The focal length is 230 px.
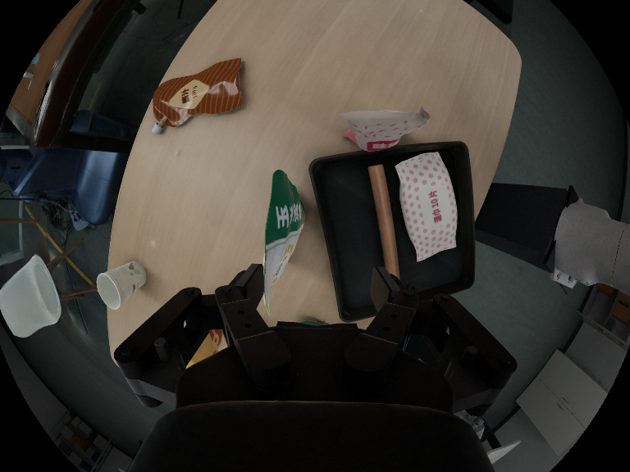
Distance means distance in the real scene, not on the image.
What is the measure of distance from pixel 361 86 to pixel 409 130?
15.9 cm

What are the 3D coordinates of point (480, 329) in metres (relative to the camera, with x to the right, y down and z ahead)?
(0.066, 0.037, 0.070)

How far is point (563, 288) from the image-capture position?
280 mm

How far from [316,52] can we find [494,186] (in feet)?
1.733

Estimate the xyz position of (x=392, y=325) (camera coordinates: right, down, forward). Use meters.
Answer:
(0.026, 0.031, 0.071)

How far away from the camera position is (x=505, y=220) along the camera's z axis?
15.51 inches

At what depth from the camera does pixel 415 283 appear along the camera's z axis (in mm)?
405

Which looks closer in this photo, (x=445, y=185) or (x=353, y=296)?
(x=445, y=185)

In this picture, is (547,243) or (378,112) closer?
(378,112)

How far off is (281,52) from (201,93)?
0.518ft

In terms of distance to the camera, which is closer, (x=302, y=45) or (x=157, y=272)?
(x=302, y=45)

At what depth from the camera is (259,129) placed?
34.5 centimetres

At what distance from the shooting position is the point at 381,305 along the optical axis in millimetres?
121

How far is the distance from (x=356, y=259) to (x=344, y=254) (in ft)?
0.075

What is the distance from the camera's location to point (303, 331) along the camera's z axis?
7.8 cm

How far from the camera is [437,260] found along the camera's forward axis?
1.303 feet

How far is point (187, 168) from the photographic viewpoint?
1.162 feet

